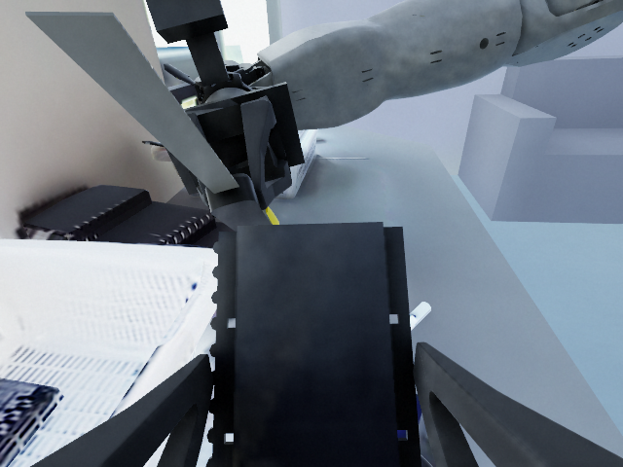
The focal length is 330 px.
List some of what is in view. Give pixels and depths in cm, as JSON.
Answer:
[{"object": "black rectangular block", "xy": [324, 390], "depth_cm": 10.2}, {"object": "knife", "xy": [119, 71], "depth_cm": 7.4}]

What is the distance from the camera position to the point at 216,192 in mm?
162

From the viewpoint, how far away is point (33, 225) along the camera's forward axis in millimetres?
390

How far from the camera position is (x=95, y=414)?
293 millimetres

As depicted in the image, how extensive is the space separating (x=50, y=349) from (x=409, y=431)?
0.403 metres

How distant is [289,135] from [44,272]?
0.284 metres

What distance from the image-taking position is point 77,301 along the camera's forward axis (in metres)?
0.332

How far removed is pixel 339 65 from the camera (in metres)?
0.322

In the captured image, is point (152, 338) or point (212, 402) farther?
point (152, 338)

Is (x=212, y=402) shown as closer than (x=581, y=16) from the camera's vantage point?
Yes

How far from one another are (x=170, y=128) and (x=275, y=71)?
242 mm

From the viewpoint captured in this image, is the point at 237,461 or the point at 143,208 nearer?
the point at 237,461

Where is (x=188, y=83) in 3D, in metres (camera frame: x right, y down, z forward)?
(-0.321, -0.391, 0.849)

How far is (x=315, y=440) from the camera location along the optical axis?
0.099 metres

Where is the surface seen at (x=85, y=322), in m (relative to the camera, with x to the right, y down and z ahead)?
(-0.234, 0.092, 0.338)

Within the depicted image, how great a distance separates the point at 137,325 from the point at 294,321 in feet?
0.952

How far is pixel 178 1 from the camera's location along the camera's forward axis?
196 millimetres

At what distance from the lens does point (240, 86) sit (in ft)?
0.957
